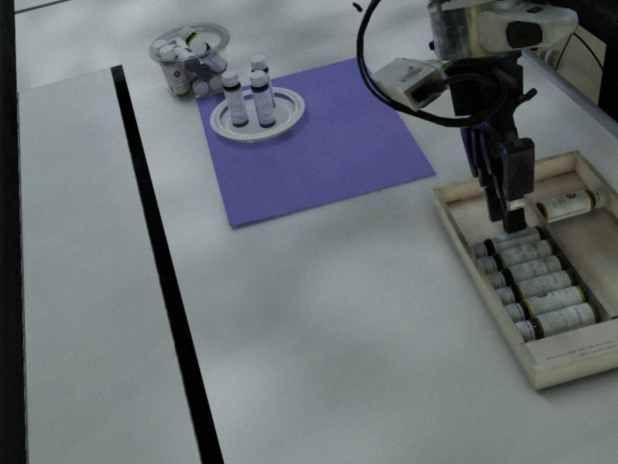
The white bottle located at 563,203 — depth? 857 millimetres.
What depth would a depth sensor at the camera report for the surface at 396,118? 1072 millimetres.
Not the pixel distance, the real one: how far is the surface at 201,107 from the white bottle located at 563,203? 556 millimetres.
Find the depth of the surface at 14,416. 847 millimetres.
For this image, determine the depth of the surface at 114,104. 1218 millimetres.
What's the front-to-back distance from the surface at 62,461 to the surface at 115,293, relative to the camera? 164 millimetres.
How much distance lies between the surface at 396,118 and the surface at 114,104, point to point? 441 millimetres.
what is distance of the surface at 63,392 to the camera 790 millimetres.
